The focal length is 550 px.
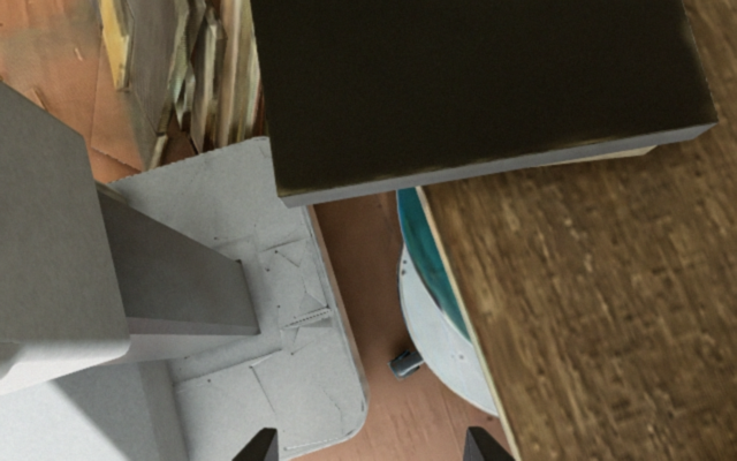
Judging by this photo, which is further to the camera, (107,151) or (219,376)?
(107,151)

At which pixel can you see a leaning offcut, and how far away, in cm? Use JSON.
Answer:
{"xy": [212, 68], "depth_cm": 81.7}

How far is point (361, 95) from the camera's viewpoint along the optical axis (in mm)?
188

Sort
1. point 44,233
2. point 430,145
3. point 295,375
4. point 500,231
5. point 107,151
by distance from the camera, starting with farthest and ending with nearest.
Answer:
1. point 107,151
2. point 295,375
3. point 44,233
4. point 500,231
5. point 430,145

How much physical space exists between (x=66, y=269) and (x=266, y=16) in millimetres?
204

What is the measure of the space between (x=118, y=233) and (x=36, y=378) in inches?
5.45

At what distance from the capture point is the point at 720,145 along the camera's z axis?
0.706 feet

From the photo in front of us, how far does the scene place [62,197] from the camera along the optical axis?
0.334 metres

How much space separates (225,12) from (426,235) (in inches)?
16.06

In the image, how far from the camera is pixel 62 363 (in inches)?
12.02

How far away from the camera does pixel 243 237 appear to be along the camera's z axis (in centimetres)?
87.6

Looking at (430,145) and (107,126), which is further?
(107,126)

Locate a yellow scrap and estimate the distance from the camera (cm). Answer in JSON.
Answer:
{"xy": [119, 24], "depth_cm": 103.2}

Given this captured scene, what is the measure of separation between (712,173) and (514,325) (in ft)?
0.323

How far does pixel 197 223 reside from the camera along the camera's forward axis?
87.9 centimetres

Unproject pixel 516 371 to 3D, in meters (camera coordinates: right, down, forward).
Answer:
(0.054, 0.052, 0.201)

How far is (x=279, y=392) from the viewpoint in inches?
32.52

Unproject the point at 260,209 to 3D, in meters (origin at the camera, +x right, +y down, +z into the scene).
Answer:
(-0.173, -0.034, 0.881)

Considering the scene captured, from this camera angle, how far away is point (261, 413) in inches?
32.31
